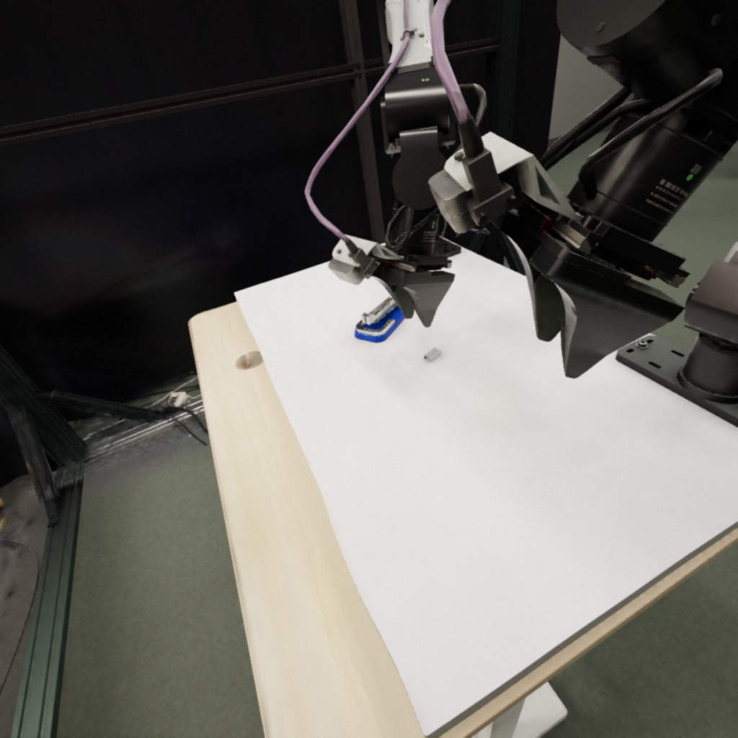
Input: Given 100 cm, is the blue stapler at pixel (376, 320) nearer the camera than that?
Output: yes
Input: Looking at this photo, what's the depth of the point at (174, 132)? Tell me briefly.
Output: It's 136.5 cm away.
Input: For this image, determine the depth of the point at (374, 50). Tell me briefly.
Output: 154.3 cm or so.
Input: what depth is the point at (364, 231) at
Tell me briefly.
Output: 190.6 cm, roughly.
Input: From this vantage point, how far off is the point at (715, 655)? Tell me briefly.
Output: 77.0 cm from the camera.
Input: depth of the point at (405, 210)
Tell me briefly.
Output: 46.6 cm, roughly.
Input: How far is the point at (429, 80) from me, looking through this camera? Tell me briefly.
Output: The point at (429, 80) sits about 41.9 cm away.
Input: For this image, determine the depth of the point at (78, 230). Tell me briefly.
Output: About 135.6 cm from the camera.
